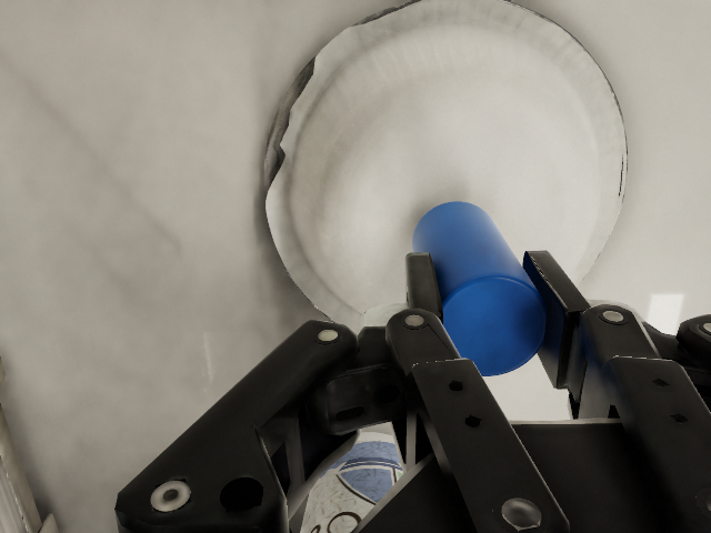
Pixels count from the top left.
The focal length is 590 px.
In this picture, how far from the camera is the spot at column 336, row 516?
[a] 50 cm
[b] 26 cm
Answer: [b] 26 cm
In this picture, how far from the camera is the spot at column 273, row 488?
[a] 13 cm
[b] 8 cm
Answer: [b] 8 cm
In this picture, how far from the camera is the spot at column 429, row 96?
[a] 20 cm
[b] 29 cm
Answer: [a] 20 cm
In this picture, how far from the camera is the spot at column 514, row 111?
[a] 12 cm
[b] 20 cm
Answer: [b] 20 cm
